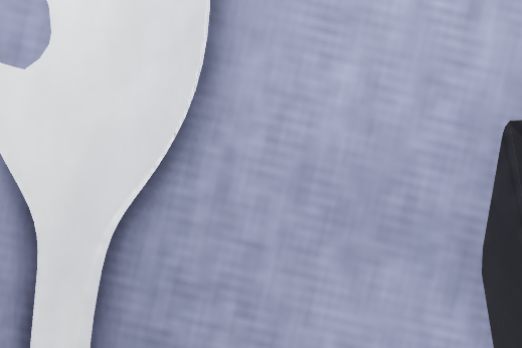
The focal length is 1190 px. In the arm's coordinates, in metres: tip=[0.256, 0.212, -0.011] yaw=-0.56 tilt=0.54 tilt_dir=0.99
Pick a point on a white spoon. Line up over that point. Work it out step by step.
White spoon: pixel (110, 110)
Spot straight below the gripper: (162, 155)
Offset right in the picture: about -0.006 m
Offset up in the picture: about 0.004 m
Picture right, in the arm's axes = (cos(yaw), sin(yaw)) = (cos(-0.56), sin(-0.56)) = (0.847, -0.531)
Picture up, in the arm's axes = (-sin(yaw), cos(yaw)) = (0.531, 0.847)
Move = offset right * picture right + offset up * picture up = -0.006 * (0.847, -0.531) + 0.004 * (0.531, 0.847) = (-0.003, 0.007) m
New position = tip + move = (0.256, 0.212) + (-0.003, 0.007) = (0.253, 0.219) m
Length of the move = sqrt((-0.003)^2 + 0.007^2) = 0.008 m
Already lined up (within 0.02 m)? 0.008 < 0.02, so yes
